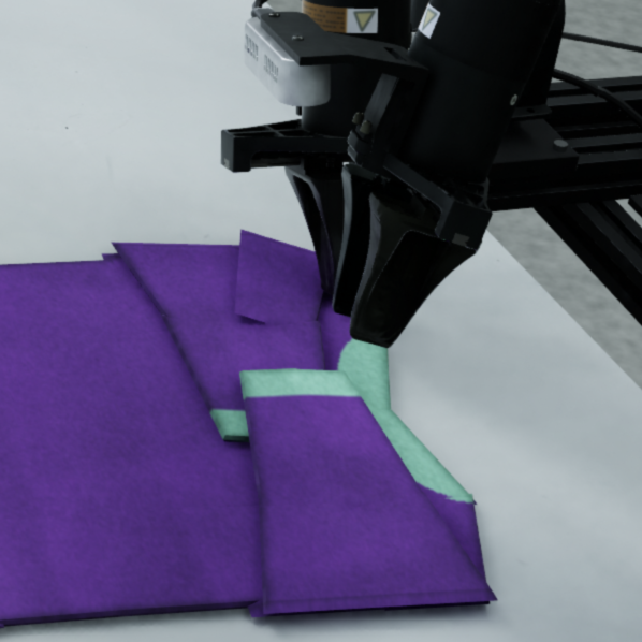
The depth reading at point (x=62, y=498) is 1.30 m.
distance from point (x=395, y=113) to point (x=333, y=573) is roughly 0.22 m
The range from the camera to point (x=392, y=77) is 1.29 m.
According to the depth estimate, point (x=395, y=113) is 1.28 m from the camera.
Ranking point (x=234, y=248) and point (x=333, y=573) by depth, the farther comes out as point (x=234, y=248).
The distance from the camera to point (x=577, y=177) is 1.73 m.
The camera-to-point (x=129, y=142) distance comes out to 1.62 m.
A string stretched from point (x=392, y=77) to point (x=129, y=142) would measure 0.36 m.
